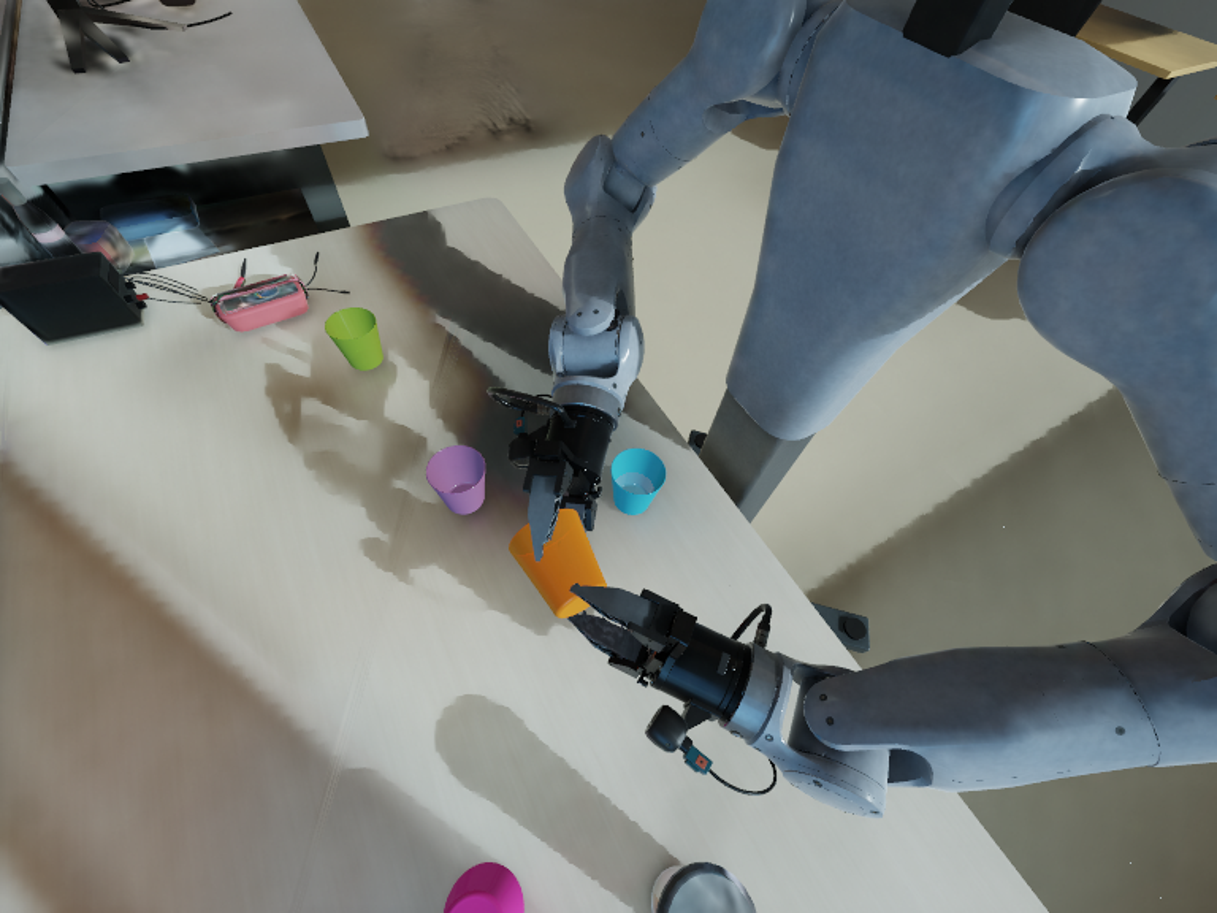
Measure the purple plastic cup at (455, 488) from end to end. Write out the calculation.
True span ≈ 9.4 cm
Edge pixels: (455, 445), (455, 513)
Apparent span = 513 - 445 = 68 px
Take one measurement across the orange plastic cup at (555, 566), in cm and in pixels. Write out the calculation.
True span ≈ 6.5 cm
Edge pixels: (529, 580), (592, 548)
Apparent span = sqrt((592 - 529)^2 + (580 - 548)^2) = 71 px
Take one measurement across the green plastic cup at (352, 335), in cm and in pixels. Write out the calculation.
True span ≈ 10.0 cm
Edge pixels: (347, 307), (359, 369)
Apparent span = sqrt((359 - 347)^2 + (369 - 307)^2) = 63 px
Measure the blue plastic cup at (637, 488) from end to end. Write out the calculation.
True span ≈ 9.6 cm
Edge pixels: (637, 448), (637, 515)
Apparent span = 515 - 448 = 67 px
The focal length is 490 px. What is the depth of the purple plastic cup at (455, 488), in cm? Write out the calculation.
Distance from the camera = focal length * true span / apparent span = 490 * 9.4 / 68 = 67.7 cm
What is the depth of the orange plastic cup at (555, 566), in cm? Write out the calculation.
Distance from the camera = focal length * true span / apparent span = 490 * 6.5 / 71 = 44.9 cm
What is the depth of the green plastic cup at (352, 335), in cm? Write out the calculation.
Distance from the camera = focal length * true span / apparent span = 490 * 10.0 / 63 = 77.8 cm
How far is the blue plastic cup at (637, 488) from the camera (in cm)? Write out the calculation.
Distance from the camera = focal length * true span / apparent span = 490 * 9.6 / 67 = 70.2 cm
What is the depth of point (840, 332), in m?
0.495
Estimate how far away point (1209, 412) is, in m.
0.303
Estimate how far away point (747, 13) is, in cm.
45.1
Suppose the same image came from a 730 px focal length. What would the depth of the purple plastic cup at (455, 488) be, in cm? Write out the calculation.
Distance from the camera = focal length * true span / apparent span = 730 * 9.4 / 68 = 100.9 cm
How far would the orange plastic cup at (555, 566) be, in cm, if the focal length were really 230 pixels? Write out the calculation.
Distance from the camera = focal length * true span / apparent span = 230 * 6.5 / 71 = 21.1 cm
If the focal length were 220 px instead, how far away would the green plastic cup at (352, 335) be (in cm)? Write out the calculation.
Distance from the camera = focal length * true span / apparent span = 220 * 10.0 / 63 = 34.9 cm
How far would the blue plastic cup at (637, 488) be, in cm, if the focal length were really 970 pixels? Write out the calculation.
Distance from the camera = focal length * true span / apparent span = 970 * 9.6 / 67 = 139.0 cm
